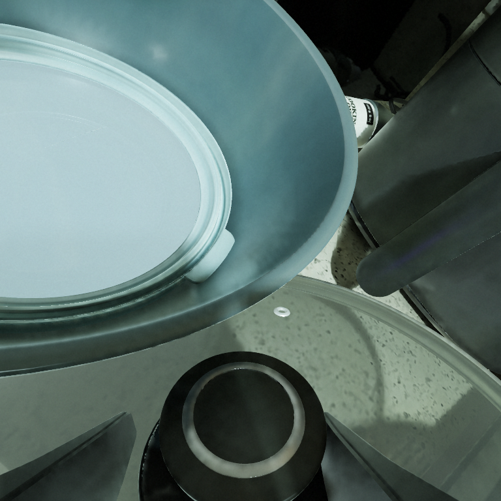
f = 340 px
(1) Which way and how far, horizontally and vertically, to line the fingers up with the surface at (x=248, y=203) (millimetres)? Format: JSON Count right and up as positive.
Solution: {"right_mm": 7, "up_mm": 13}
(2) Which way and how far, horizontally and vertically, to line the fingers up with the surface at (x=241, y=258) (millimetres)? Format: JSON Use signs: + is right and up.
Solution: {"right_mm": 3, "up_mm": 5}
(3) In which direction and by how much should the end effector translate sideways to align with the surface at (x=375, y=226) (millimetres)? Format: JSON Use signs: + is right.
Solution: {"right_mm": 123}
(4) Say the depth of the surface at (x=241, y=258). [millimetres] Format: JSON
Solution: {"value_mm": 181}
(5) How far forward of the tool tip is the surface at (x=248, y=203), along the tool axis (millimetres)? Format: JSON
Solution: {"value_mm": 143}
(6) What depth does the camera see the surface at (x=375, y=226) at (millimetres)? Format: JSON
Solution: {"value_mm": 313}
